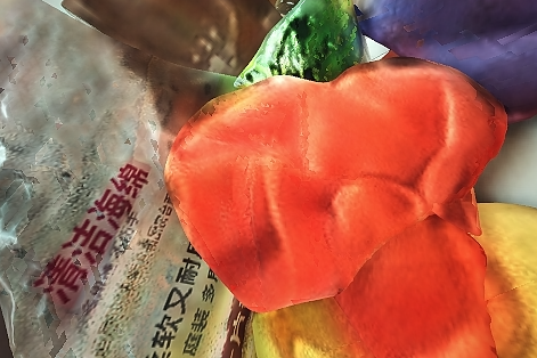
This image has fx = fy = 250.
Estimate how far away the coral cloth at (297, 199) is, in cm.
13.6
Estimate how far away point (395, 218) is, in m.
0.143
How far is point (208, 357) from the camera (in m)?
0.155
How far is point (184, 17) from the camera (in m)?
0.244
